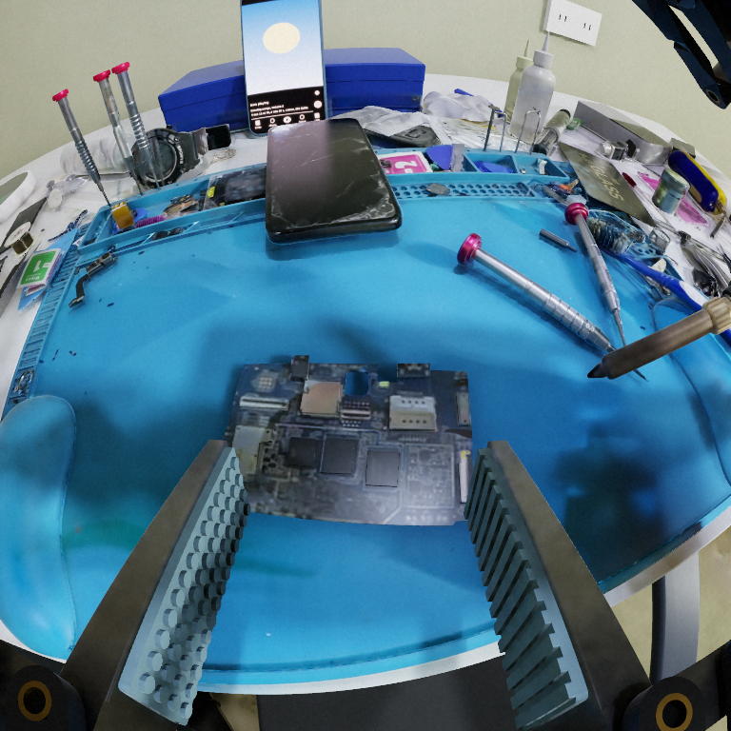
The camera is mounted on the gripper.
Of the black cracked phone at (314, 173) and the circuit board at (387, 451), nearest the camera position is the circuit board.
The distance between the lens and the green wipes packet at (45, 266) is 185 mm.
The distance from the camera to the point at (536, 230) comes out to 206 mm.
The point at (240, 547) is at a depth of 111 mm.
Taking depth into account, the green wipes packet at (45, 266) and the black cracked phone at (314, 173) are 207 mm apart.
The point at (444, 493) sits 118 mm from the camera.
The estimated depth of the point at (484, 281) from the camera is 179 mm.
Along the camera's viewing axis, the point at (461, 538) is 113 mm out.
